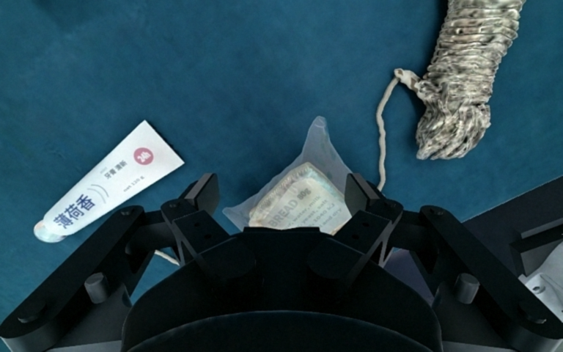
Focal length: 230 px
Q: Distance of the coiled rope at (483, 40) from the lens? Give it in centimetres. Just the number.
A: 15.1
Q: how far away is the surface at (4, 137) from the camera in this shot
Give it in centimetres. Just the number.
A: 23.0
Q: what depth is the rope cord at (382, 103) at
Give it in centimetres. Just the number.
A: 20.3
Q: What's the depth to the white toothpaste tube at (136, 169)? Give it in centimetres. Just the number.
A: 22.6
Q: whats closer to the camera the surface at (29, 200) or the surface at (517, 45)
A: surface at (517, 45)
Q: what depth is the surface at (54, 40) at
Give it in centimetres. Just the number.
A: 19.2
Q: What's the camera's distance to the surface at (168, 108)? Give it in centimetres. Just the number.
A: 21.4
